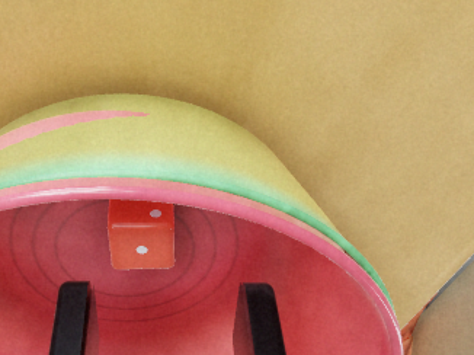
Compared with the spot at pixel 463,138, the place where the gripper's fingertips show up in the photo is lower.
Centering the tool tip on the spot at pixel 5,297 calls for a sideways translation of 0.05 meters to the left.
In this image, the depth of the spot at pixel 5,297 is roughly 0.17 meters.
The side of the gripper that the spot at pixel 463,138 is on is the right.
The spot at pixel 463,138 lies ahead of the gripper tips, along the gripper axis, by 0.03 meters.
